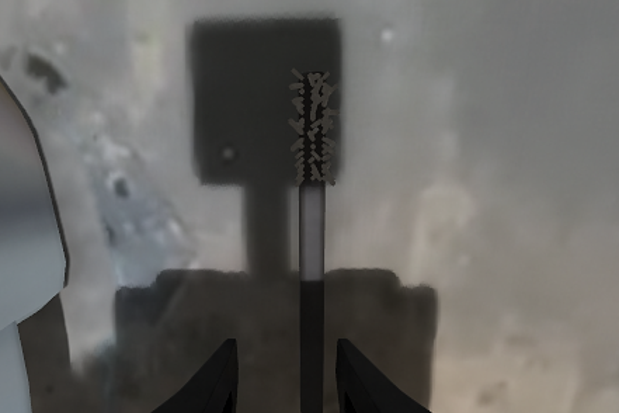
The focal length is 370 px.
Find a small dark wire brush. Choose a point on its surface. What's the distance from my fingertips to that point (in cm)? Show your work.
Where the fingertips would meet: pixel (286, 355), depth ≈ 11.4 cm
Small dark wire brush: pixel (312, 261), depth ≈ 11.1 cm
Forward = object depth - fingertip depth = 11.1 - 11.4 = -0.3 cm
Right of the fingertips ≈ 0.7 cm
Down from the fingertips ≈ -2.9 cm
Distance = √(forward² + right² + down²) = √((-0.3)² + 0.7² + (-2.9)²) = 3.0 cm
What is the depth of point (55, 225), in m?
0.12
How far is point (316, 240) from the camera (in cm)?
11.0
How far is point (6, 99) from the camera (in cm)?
10.7
